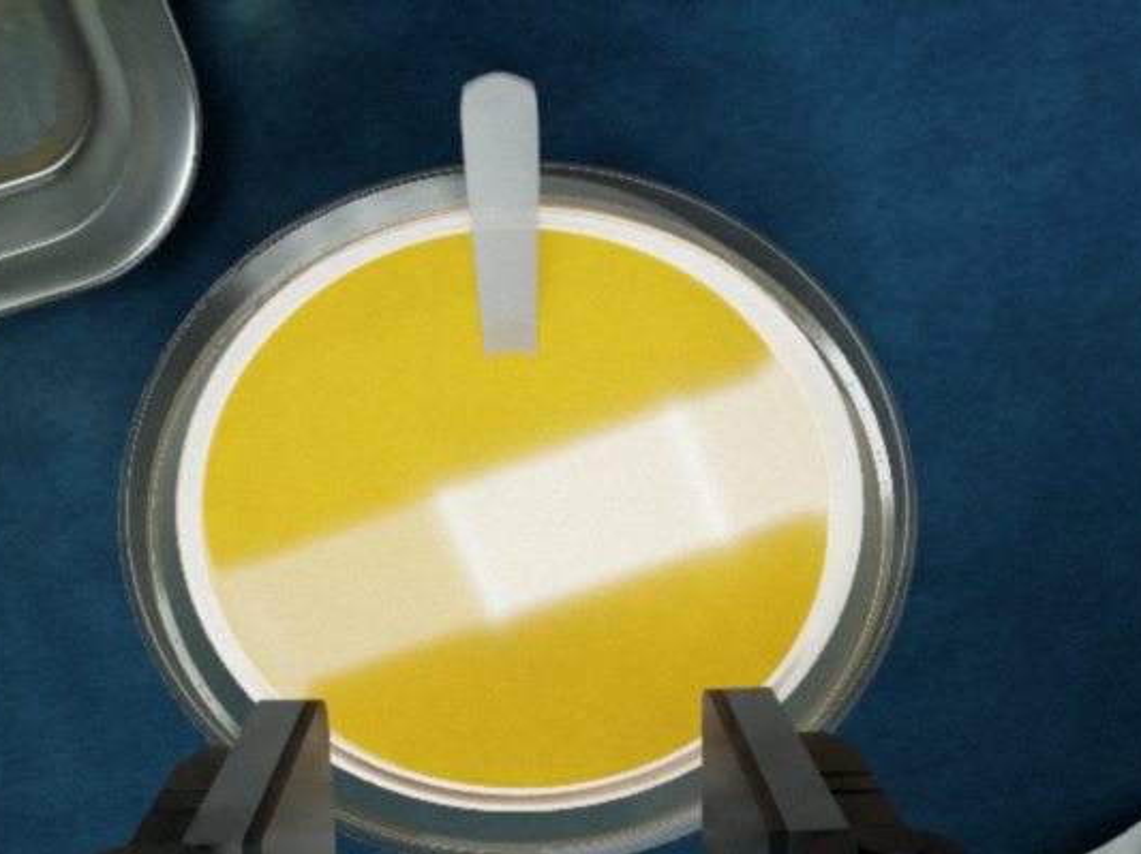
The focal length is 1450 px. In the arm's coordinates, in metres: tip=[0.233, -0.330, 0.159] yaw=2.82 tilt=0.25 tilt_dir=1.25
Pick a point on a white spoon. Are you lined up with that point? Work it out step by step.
White spoon: at (516, 176)
Where the gripper would land: (510, 421)
Gap right in the picture ≈ 0.002 m
Gap up in the picture ≈ 0.045 m
Picture right, in the arm's axes = (cos(yaw), sin(yaw)) = (cos(2.82), sin(2.82)) = (-0.949, 0.316)
Picture up, in the arm's axes = (-sin(yaw), cos(yaw)) = (-0.316, -0.949)
Move = gap right × picture right + gap up × picture up = 0.002 × (-0.949, 0.316) + 0.045 × (-0.316, -0.949) = (-0.016, -0.042) m
Goal = tip + move = (0.233, -0.330) + (-0.016, -0.042) = (0.217, -0.372) m
Distance to move = √((-0.016)² + (-0.042)²) = 0.045 m
Lined up (within 0.02 m)? 0.045 ≥ 0.02, so no
